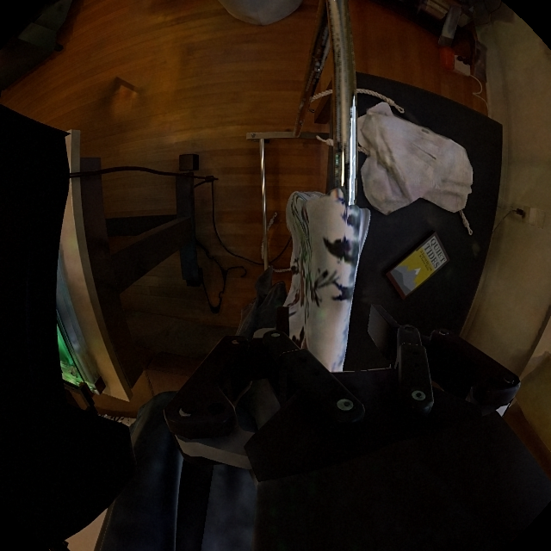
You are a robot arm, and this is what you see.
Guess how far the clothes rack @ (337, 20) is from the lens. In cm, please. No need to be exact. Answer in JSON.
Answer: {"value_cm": 10}
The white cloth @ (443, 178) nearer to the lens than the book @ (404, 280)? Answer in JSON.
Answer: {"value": true}
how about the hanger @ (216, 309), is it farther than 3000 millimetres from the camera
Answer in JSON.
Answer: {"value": false}
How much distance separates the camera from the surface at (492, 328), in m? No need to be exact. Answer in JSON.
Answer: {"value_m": 0.85}
